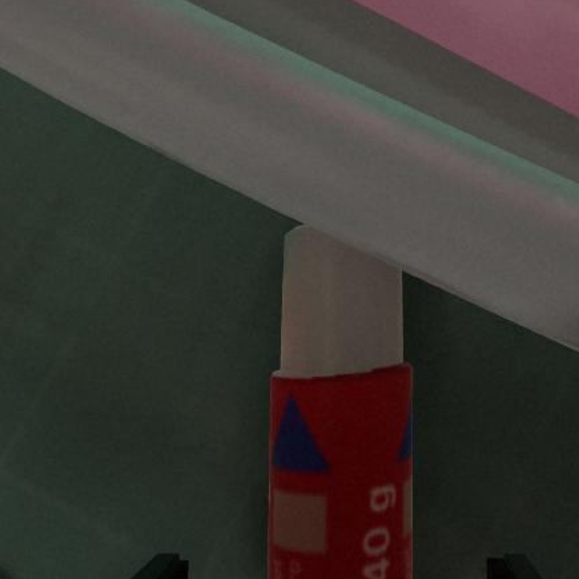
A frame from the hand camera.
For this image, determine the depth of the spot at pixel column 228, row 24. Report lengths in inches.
4.0 inches
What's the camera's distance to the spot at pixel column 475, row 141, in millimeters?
99 millimeters
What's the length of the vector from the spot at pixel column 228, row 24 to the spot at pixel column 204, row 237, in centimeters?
8.3 centimeters
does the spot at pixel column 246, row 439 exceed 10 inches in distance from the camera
nope
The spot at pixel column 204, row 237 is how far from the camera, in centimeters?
18.2 centimeters
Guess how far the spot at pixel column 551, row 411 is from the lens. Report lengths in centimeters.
17.3 centimeters
